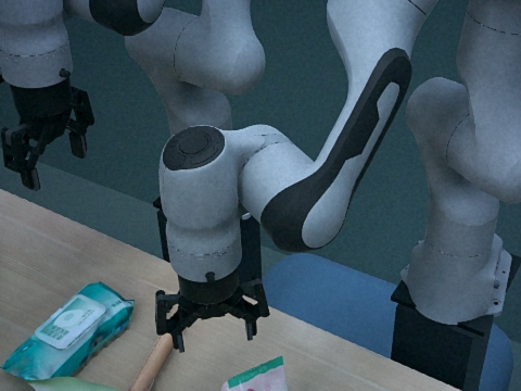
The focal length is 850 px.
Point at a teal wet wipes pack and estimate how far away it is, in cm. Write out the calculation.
Pixel: (102, 319)
Opposite edges: (51, 316), (88, 357)
Span in pixels = sqrt((88 - 51)^2 + (357 - 316)^2) = 55 px
Physical span: about 8.8 cm
Depth = focal length * physical span / span in pixels = 850 * 8.8 / 55 = 136.0 cm
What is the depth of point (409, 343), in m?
1.496
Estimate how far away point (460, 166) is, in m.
1.229
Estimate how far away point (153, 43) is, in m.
1.396
